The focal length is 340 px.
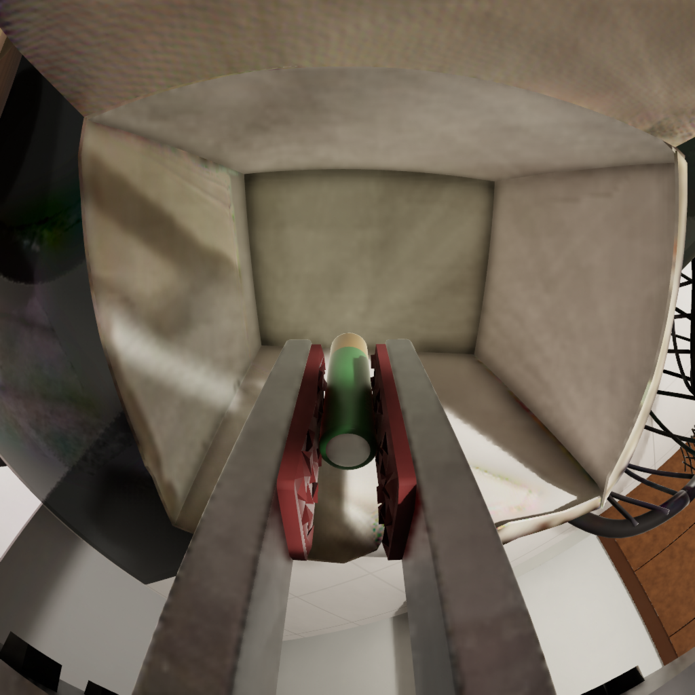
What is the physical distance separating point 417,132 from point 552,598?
2.028 meters

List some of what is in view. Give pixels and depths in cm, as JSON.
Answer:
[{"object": "black wire chair", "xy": [622, 531], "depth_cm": 21.1}]

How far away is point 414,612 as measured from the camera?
1.16 inches

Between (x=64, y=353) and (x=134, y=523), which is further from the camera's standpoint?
(x=134, y=523)

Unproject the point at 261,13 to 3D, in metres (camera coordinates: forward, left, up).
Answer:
(0.023, 0.009, 0.036)

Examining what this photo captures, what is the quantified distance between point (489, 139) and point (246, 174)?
0.104 m

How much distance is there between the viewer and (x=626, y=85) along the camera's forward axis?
1.00 inches

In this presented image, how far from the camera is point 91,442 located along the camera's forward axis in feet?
0.631

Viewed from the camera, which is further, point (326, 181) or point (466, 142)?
point (326, 181)

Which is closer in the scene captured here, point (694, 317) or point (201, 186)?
point (201, 186)

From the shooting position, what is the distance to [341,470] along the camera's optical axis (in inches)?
3.38

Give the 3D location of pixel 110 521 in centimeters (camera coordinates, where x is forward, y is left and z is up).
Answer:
(23.0, 21.6, -15.9)

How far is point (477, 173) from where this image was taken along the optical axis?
0.114 metres

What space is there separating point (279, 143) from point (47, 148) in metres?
0.169

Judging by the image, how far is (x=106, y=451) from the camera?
19.4 cm

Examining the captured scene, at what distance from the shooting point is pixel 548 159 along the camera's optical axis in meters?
0.069

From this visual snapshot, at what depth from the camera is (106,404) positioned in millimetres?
178

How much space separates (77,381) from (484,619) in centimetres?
24.2
